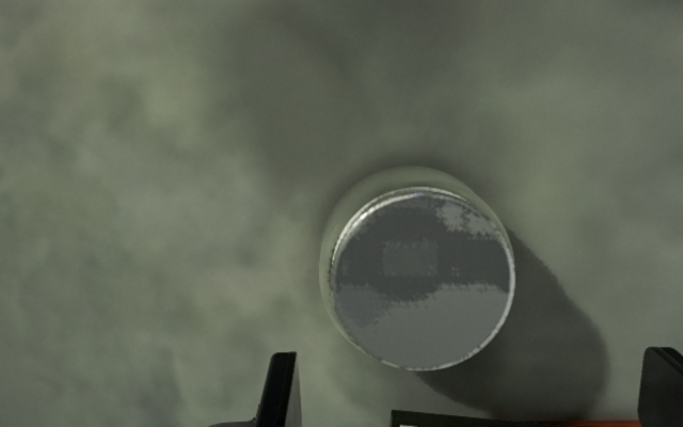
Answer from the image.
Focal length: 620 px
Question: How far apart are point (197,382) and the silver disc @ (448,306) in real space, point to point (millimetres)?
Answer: 136

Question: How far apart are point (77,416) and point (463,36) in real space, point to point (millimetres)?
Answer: 244

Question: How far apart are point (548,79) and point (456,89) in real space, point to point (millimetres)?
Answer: 38

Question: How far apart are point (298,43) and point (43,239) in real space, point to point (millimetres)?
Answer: 140

